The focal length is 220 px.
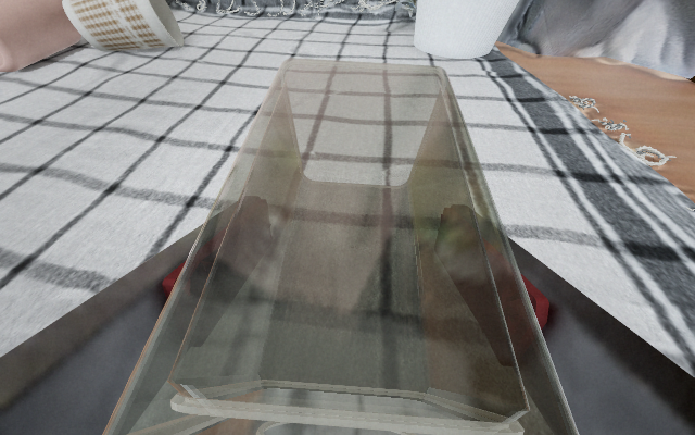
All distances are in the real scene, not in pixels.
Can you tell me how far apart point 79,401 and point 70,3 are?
0.457 metres

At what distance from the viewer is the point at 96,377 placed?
2.6 centimetres

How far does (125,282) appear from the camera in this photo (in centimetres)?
3.4

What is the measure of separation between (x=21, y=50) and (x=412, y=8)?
52.3 centimetres

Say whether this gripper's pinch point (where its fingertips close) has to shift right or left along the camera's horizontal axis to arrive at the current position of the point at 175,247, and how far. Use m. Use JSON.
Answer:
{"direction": "left", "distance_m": 0.036}

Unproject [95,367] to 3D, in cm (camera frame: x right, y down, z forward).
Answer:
(-3.1, 1.8, 2.6)

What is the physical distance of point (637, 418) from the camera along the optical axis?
2.3cm

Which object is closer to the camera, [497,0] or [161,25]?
[497,0]

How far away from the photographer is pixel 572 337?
0.030 meters

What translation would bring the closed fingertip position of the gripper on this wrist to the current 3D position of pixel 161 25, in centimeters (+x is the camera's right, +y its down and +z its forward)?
(-23.5, -24.3, 19.7)

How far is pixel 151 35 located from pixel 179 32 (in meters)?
0.059

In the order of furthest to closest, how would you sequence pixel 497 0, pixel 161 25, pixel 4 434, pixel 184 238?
pixel 161 25 > pixel 497 0 > pixel 184 238 > pixel 4 434

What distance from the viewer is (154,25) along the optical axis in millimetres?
270

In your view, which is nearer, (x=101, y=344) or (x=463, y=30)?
(x=101, y=344)

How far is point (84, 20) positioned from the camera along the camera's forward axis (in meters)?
0.256

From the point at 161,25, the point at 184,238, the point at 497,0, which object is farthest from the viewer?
the point at 161,25

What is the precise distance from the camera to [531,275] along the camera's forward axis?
38 mm

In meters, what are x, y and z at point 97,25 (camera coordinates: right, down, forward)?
(-0.303, -0.232, 0.261)

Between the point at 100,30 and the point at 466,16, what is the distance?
44.4cm

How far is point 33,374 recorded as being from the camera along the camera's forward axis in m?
0.022

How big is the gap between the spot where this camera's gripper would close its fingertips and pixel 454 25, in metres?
0.332

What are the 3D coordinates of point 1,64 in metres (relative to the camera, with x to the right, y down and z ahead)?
(-0.381, -0.168, 0.237)

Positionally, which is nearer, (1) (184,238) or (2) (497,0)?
(1) (184,238)

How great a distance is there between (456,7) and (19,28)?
1.602 feet

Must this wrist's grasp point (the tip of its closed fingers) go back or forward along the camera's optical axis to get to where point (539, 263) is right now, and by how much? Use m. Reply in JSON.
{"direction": "back", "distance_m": 0.032}

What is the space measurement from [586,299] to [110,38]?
47.7 centimetres

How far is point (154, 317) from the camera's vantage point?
3.4 cm
